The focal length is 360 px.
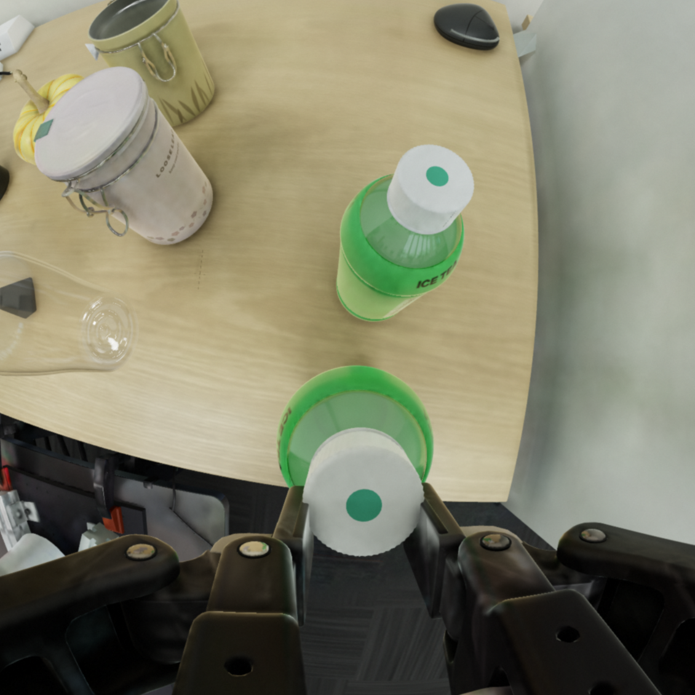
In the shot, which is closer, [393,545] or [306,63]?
[393,545]

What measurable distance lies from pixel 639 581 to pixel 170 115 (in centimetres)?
45.9

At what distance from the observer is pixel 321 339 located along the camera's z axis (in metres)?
0.324

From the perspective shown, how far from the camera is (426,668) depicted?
110.8cm

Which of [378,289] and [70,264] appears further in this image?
[70,264]

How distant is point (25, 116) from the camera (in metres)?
0.248

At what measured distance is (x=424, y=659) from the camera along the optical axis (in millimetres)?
1109

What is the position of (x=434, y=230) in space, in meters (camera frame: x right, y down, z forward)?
(0.036, -0.048, 0.138)

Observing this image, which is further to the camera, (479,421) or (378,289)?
(479,421)

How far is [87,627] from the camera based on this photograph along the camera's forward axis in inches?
1.35

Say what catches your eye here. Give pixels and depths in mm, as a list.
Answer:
- clear carafe (6, 292): 143 mm
- white canister (125, 162): 179 mm
- beige canister (167, 65): 232 mm
- black mouse (480, 36): 321 mm

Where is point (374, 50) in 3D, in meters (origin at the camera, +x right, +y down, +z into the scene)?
(0.038, -0.369, 0.337)

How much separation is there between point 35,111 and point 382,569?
4.872 ft

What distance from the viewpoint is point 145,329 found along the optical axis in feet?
1.036

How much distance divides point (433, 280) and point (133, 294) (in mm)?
297

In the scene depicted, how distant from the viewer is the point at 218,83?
1.073 ft

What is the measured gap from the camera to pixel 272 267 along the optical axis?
0.324 m

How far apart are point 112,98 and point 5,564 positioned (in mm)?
547
